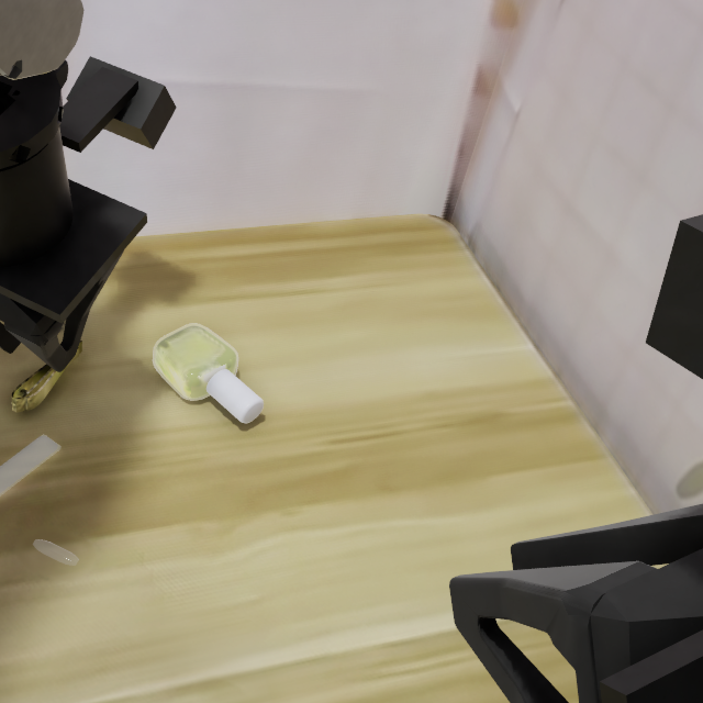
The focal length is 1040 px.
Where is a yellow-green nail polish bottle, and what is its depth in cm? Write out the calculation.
Pixel: (202, 348)
Edge pixels: (165, 382), (221, 338)
Apparent span = sqrt((221 - 165)**2 + (382 - 338)**2) = 71 px
True span ~ 3.8 cm
Depth = focal length * true span / apparent span = 1040 * 3.8 / 71 = 55.7 cm
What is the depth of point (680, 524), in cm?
23.2
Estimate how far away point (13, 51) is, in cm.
32.4
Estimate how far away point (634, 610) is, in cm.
19.6
